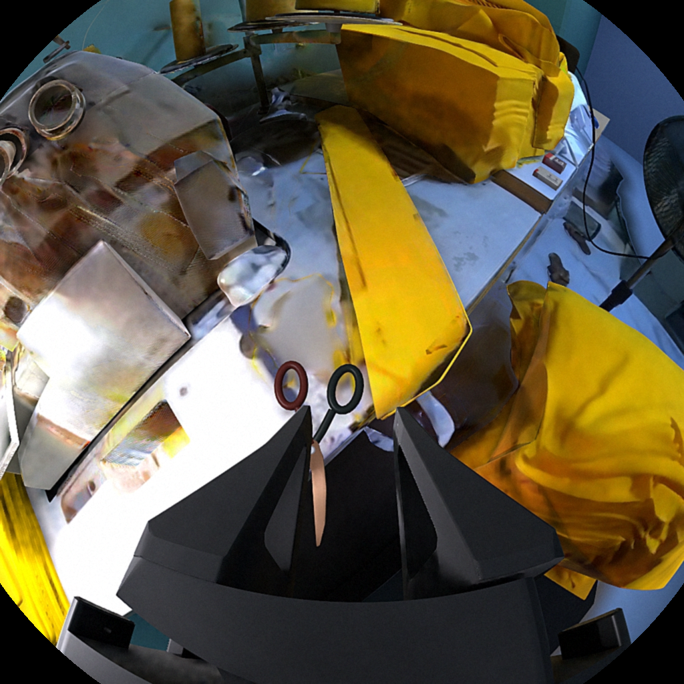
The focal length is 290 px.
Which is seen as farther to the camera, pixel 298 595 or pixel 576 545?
pixel 298 595

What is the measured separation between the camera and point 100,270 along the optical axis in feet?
0.359

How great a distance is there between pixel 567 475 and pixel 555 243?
1.475 metres

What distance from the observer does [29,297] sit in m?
0.086

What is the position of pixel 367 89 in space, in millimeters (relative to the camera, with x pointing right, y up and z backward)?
(32, 321, -268)

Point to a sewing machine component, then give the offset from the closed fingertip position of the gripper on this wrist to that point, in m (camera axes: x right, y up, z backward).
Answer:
[131, 336], offset (-0.130, 0.033, -0.031)

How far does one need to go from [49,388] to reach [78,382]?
0.074ft

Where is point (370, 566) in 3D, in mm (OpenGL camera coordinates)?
(76, -599, -604)

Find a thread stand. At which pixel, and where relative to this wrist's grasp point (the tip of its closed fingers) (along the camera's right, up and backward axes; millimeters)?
(317,17), offset (-22, 267, -3)

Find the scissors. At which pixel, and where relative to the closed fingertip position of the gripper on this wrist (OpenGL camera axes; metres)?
(318, 500), offset (-0.017, -0.056, -0.029)

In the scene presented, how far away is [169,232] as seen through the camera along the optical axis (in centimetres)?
14.1

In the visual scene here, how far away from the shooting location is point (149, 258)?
141 mm

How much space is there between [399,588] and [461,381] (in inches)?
25.57

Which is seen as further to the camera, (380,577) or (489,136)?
(380,577)

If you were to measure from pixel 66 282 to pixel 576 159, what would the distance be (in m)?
0.553

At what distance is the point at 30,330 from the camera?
9.0cm

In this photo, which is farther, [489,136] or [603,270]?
[603,270]

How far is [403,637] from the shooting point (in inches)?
0.97

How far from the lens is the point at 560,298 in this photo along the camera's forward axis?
0.321m

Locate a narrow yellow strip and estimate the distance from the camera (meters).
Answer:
(414, 302), 0.182 meters

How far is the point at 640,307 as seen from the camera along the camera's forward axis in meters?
0.961
